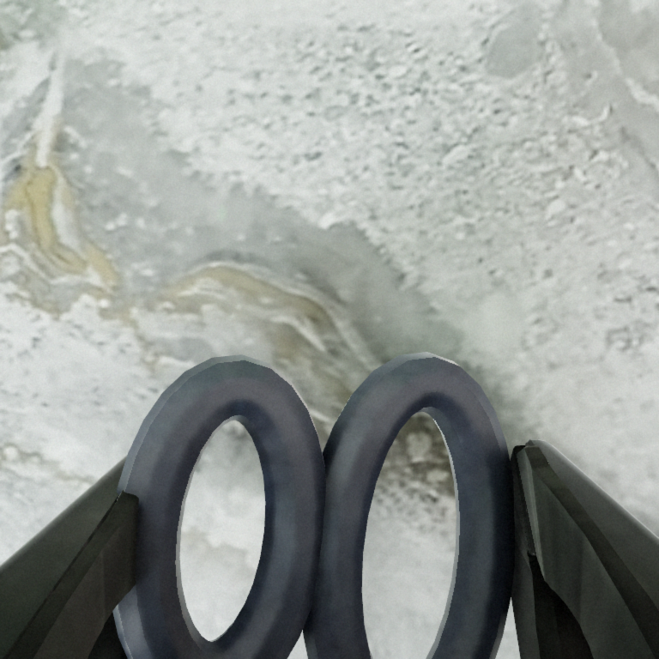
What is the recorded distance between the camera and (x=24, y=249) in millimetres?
137

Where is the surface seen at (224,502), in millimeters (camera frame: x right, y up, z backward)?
(-21, -35, -138)

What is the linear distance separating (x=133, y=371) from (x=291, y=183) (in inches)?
1.92

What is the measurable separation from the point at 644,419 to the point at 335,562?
0.084 metres

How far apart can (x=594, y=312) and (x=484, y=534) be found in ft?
0.213

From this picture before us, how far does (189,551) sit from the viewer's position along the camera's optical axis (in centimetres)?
13.8

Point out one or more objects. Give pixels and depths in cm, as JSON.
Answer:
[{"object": "scissors", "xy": [319, 545], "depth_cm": 8.3}]

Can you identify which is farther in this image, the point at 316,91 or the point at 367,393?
the point at 316,91

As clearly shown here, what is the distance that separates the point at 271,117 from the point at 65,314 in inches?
2.23

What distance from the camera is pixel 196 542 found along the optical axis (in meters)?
0.138

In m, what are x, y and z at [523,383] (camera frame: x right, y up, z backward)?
(0.039, -0.011, -0.138)

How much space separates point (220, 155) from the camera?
0.137 metres

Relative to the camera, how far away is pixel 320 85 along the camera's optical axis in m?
0.137

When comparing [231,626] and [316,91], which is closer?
[231,626]

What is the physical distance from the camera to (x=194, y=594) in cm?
13.8

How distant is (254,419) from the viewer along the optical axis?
0.082 m

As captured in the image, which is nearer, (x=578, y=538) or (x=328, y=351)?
(x=578, y=538)

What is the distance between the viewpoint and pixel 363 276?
137 mm
